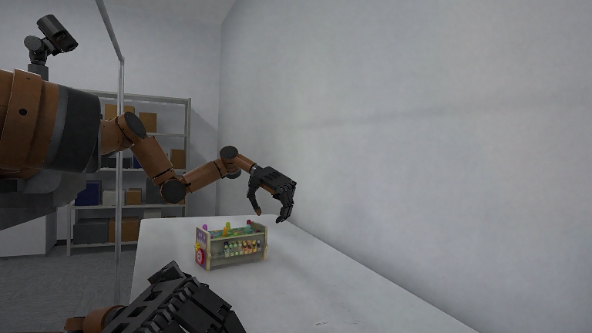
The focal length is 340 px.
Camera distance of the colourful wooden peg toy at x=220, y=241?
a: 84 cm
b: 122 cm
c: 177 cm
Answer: b: 122 cm
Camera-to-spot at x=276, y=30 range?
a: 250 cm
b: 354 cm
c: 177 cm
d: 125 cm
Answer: a: 250 cm
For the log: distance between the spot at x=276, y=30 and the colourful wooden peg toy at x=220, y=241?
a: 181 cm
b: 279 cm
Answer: a: 181 cm
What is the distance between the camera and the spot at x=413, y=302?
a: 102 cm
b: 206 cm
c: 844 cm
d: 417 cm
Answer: a: 102 cm
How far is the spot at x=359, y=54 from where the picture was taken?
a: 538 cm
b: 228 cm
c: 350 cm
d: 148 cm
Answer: d: 148 cm
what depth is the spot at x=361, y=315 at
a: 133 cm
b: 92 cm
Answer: b: 92 cm
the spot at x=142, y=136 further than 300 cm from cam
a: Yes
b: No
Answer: b: No
